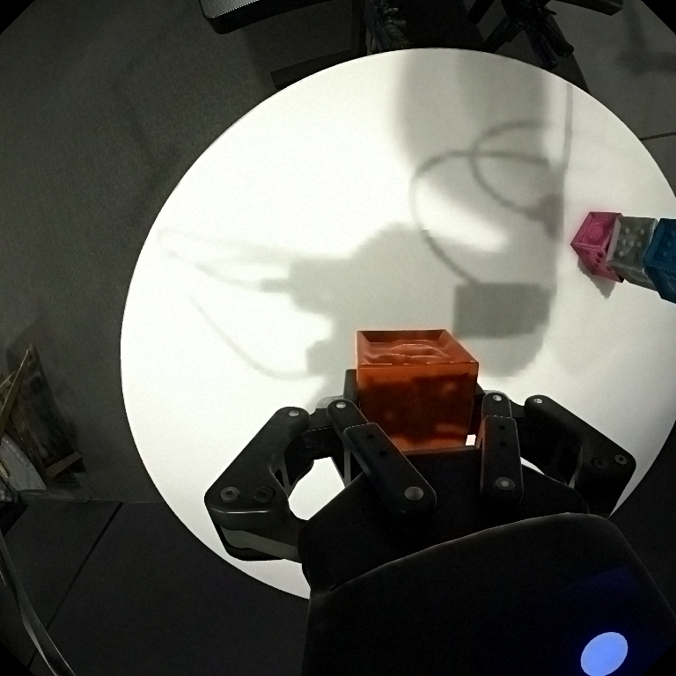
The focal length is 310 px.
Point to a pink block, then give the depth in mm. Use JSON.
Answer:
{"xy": [596, 229], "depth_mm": 239}

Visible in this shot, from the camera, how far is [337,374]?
327 mm

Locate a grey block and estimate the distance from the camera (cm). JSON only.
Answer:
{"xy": [631, 246], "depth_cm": 19.1}

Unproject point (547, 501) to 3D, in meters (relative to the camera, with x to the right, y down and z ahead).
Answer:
(0.058, 0.045, 0.064)

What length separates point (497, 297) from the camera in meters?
0.296

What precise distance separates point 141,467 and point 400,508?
1.848m

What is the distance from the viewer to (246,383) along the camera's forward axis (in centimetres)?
33.3

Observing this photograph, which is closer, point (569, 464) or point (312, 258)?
point (569, 464)

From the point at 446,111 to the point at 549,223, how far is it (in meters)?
0.159

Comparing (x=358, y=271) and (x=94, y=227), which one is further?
(x=94, y=227)

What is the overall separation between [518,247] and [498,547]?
320mm

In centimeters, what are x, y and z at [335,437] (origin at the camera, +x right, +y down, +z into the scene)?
(-0.1, 3.9, 12.0)

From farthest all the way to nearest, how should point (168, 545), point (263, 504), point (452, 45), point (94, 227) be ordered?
point (168, 545) > point (94, 227) > point (452, 45) > point (263, 504)

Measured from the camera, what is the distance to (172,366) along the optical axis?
33.0 cm

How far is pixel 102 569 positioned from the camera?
0.952 metres

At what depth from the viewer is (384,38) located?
23.4cm

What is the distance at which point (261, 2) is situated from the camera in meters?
0.177

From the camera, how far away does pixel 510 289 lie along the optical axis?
11.53 inches

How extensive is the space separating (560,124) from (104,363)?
168.1 cm
